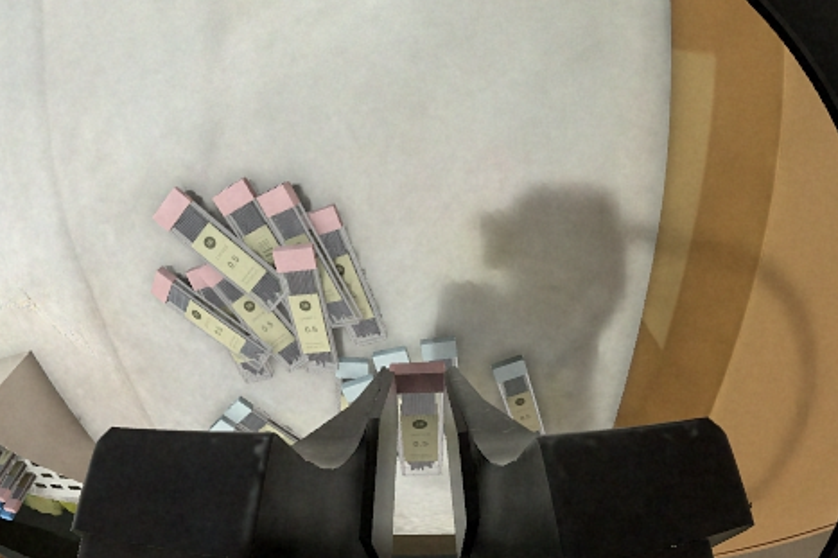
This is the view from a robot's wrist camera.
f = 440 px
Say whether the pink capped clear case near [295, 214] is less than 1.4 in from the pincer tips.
No.
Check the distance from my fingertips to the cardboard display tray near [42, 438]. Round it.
11 in.
